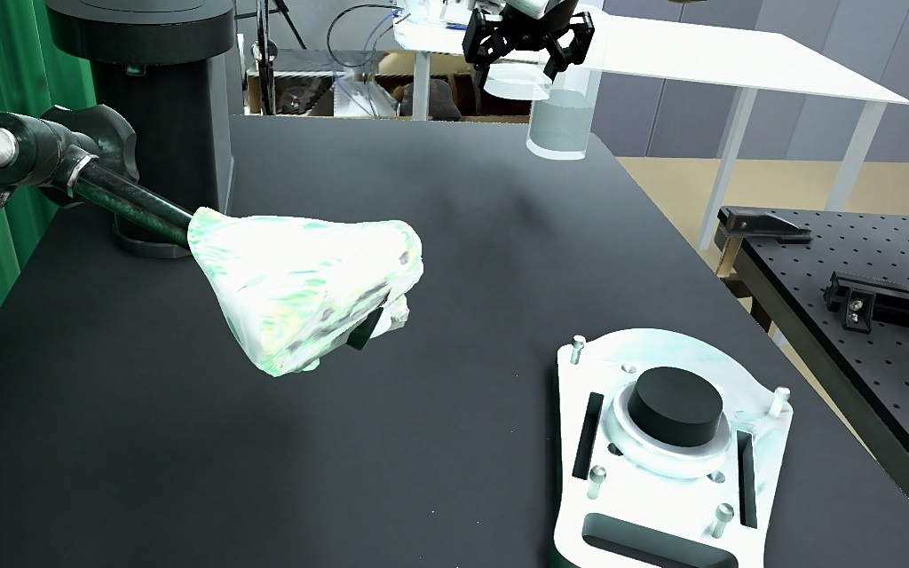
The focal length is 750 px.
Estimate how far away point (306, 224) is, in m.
0.427
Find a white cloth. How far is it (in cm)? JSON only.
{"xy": [280, 301], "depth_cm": 37.8}
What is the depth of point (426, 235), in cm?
82.4
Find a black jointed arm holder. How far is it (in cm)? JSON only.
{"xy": [62, 147], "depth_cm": 41.3}
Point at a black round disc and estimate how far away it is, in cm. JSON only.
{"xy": [686, 414], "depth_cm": 51.5}
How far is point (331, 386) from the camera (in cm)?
59.9
